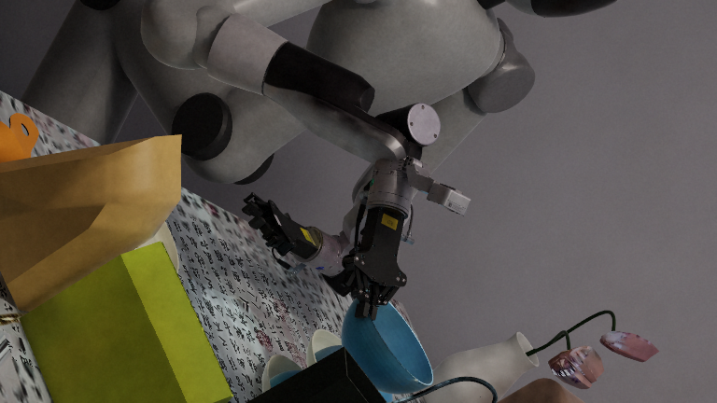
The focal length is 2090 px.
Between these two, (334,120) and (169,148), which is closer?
(169,148)

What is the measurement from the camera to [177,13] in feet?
9.160

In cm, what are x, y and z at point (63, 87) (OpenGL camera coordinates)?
(-47.6, 18.5, -337.8)

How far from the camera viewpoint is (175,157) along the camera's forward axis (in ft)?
8.026

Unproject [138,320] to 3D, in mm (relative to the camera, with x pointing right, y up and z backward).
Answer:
(-251, -136, -2389)

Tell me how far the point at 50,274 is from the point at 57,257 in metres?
0.033

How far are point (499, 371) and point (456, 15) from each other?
76.2 cm

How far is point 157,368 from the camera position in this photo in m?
2.366

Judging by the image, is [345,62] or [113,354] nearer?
[113,354]

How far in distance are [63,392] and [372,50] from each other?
871mm

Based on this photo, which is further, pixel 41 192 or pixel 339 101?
pixel 339 101

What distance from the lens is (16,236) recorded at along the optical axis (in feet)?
7.971

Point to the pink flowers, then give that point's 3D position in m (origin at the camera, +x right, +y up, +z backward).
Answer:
[585, 371], at (0.360, -0.270, -3.313)

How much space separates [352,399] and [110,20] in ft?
4.113

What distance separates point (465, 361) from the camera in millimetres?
3587

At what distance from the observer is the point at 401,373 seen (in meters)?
2.656

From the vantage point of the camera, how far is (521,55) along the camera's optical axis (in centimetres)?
332.8

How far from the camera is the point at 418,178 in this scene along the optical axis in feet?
8.740
